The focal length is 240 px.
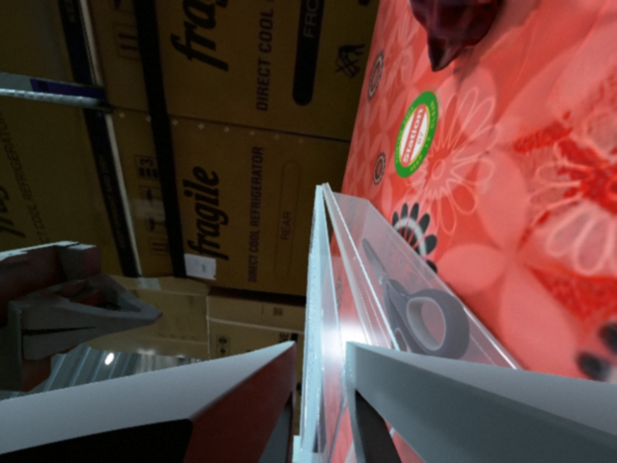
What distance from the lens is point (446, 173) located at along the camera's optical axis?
161mm

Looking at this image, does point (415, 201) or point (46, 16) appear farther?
point (46, 16)

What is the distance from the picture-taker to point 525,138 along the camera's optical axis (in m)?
0.107

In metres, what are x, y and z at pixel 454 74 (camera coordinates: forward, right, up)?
(0.167, 0.103, 0.110)

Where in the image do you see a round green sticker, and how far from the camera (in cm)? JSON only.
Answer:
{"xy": [408, 146], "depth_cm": 22.6}

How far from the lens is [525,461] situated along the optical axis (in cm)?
1.5

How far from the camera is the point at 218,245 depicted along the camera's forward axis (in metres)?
0.890

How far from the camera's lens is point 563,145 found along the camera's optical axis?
9.1cm

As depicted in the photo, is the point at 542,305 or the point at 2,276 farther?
the point at 2,276

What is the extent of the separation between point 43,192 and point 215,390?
1185 millimetres

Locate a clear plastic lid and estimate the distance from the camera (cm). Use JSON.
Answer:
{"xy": [321, 383], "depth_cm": 6.6}

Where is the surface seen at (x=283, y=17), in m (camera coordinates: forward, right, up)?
(0.610, -0.063, 0.550)

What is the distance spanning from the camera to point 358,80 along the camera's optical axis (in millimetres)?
673

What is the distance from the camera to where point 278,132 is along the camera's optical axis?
0.726 meters

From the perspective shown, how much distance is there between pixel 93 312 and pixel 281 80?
0.694 meters

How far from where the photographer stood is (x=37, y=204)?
2.669ft

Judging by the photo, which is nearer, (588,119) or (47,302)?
(588,119)

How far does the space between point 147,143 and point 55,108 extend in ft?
0.843

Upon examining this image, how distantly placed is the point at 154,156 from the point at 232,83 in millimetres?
340
